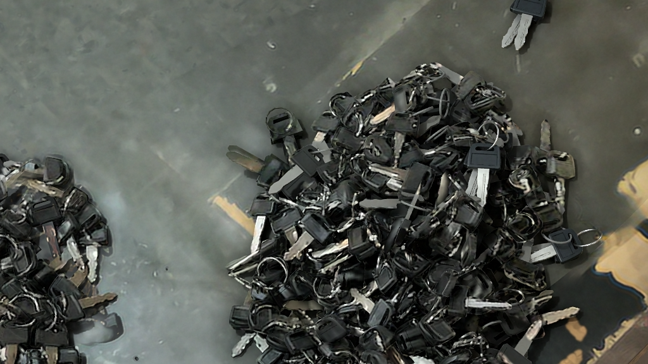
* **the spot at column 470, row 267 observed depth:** 1.7 m.
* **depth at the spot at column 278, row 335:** 1.7 m.
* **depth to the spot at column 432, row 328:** 1.7 m.
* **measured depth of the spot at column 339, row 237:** 1.7 m.
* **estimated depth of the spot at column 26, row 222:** 1.7 m.
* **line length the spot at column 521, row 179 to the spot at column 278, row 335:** 0.2 m.
